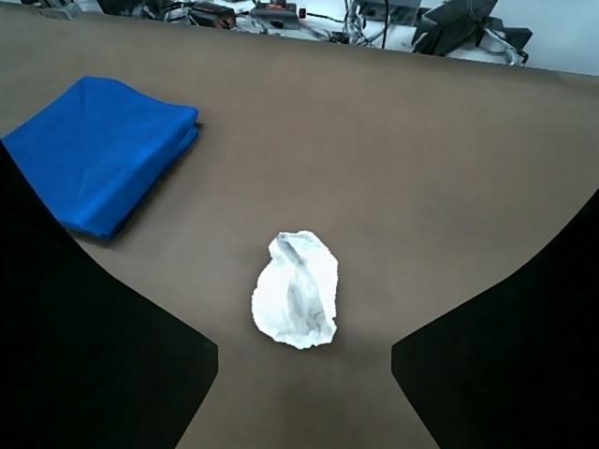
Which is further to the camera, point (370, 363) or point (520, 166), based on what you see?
point (520, 166)

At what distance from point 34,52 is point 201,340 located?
24.41 inches

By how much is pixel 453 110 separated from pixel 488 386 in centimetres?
36.4

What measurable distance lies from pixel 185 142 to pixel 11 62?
40.0 cm

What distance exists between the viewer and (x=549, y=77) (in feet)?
1.115

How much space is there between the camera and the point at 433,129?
28.0 cm

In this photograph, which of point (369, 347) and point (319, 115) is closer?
point (369, 347)

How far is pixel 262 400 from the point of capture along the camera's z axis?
0.482 feet

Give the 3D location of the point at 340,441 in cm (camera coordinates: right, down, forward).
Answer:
(2.6, 14.0, 13.7)

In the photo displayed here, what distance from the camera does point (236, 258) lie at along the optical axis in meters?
0.195

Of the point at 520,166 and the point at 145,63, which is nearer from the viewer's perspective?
the point at 520,166

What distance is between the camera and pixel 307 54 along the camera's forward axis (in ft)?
1.217

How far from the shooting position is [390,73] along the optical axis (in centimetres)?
34.4

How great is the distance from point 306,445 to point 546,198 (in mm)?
323

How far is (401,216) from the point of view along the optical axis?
21.7 centimetres

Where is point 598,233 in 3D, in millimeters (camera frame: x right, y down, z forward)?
(41, 1, 30)

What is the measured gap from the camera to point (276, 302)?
15.7cm

